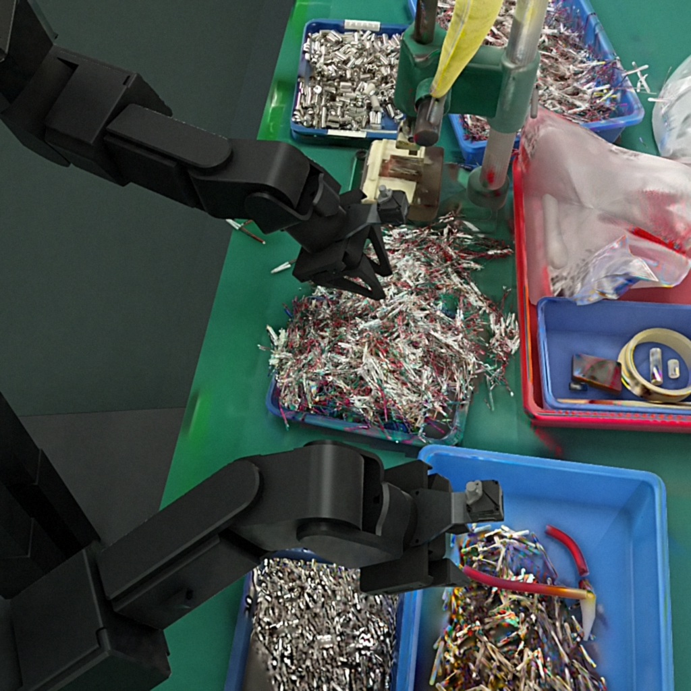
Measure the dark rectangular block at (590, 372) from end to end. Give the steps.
True size ~ 5.7 cm
Edge pixels: (571, 368), (621, 379)
Apparent size = sqrt((621 - 571)**2 + (379 - 368)**2) = 51 px
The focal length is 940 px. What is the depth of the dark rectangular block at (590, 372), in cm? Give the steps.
Depth = focal length * true size / apparent size = 940 * 5.7 / 51 = 105.1 cm
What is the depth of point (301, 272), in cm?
95.9
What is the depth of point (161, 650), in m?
0.742
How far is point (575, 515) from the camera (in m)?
0.990
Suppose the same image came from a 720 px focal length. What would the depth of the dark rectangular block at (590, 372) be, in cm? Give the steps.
Depth = focal length * true size / apparent size = 720 * 5.7 / 51 = 80.5 cm
